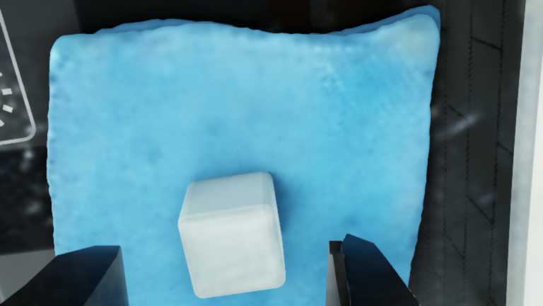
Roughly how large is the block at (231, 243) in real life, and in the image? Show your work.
Real size ~ 3.2 cm
Opposite edges: (221, 177), (239, 293)
Size in pixels = sqrt((239 - 221)**2 + (293 - 177)**2) = 117 px
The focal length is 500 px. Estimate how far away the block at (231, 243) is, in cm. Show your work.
Distance from the camera = focal length * real size / size in pixels = 500 * 3.2 / 117 = 13.7 cm
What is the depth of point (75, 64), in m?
0.131
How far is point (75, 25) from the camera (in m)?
0.135
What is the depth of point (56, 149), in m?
0.140
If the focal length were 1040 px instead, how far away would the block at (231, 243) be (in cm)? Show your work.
Distance from the camera = focal length * real size / size in pixels = 1040 * 3.2 / 117 = 28.4 cm
